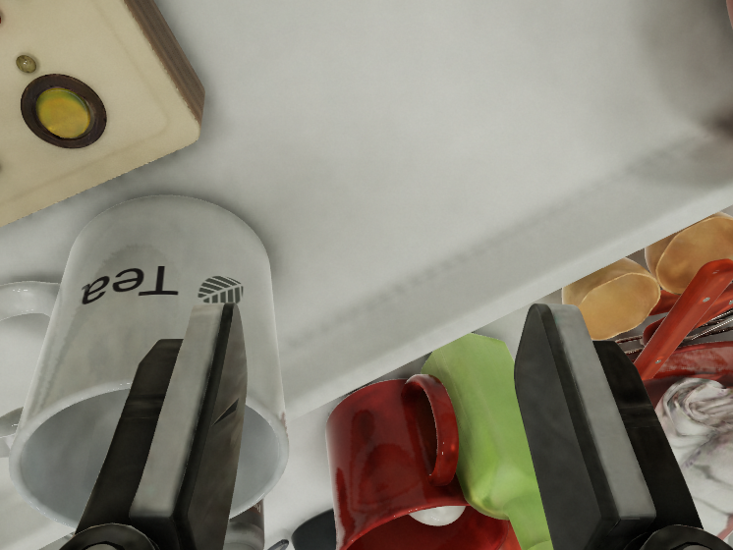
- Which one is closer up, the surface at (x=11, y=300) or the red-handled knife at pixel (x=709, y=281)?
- The surface at (x=11, y=300).
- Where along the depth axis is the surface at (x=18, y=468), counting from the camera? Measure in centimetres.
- 17.3 cm.
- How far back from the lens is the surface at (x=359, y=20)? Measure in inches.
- 8.1 in.
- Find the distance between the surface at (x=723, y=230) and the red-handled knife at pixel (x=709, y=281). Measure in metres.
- 0.038 m.
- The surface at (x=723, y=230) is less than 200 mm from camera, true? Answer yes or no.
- No.
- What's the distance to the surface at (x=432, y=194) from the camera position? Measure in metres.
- 0.258 m.
